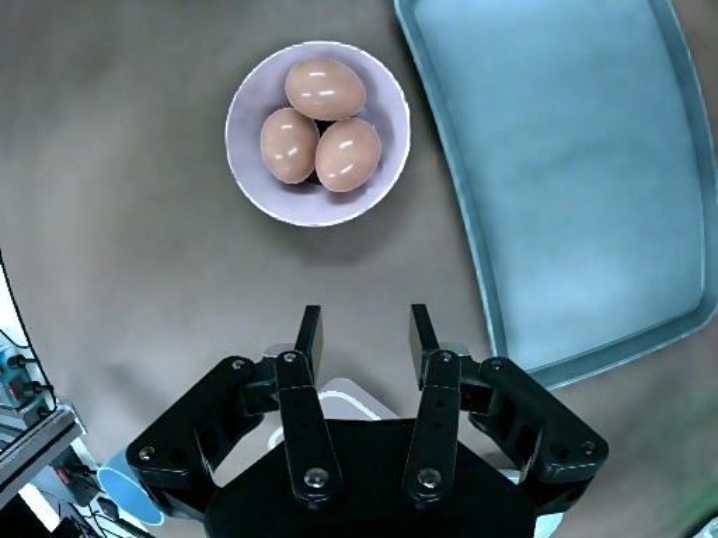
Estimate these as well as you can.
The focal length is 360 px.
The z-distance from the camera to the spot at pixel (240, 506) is 6.9 centimeters.
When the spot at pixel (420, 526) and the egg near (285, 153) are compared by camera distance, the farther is the egg near (285, 153).
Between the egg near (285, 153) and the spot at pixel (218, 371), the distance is 14.8 centimeters.
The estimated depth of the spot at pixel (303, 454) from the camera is 7.9 centimeters.
